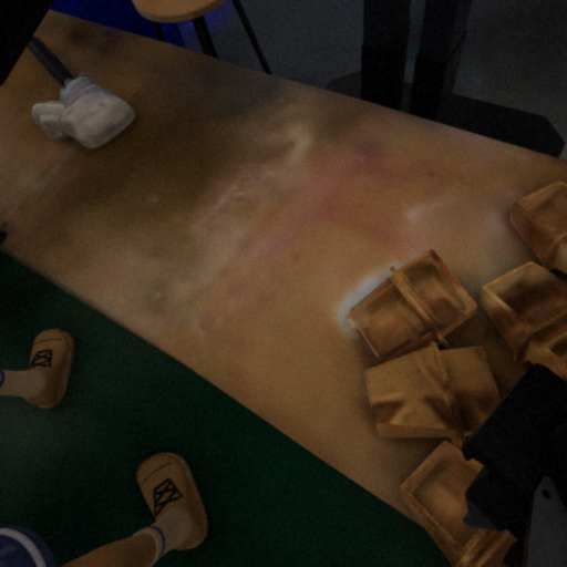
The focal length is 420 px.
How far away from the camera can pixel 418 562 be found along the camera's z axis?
28.2 cm

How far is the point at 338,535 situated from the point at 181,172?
371 mm

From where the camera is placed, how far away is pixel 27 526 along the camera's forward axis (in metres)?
0.333

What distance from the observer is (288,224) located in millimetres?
402

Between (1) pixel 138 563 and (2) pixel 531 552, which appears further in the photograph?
(1) pixel 138 563

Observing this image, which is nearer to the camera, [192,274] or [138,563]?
[138,563]

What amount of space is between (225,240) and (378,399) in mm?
206

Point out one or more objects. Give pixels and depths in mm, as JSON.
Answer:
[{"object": "doll legs", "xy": [171, 500], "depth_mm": 302}, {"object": "brown hollow box", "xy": [412, 292], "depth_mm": 318}]

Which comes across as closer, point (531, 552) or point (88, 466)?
point (531, 552)

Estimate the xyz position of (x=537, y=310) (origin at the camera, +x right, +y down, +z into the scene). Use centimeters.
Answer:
(19.7, 2.1, 32.4)

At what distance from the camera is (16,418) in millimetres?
374

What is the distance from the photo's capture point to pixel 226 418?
0.343 meters

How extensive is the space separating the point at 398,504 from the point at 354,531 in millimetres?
37

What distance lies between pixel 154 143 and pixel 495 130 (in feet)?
2.824

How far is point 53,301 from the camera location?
421mm

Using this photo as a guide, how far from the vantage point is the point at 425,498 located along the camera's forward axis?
284 mm

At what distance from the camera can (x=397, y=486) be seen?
29.3 centimetres

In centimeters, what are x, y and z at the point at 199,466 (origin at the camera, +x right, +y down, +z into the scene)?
(-6.6, 14.5, 33.1)
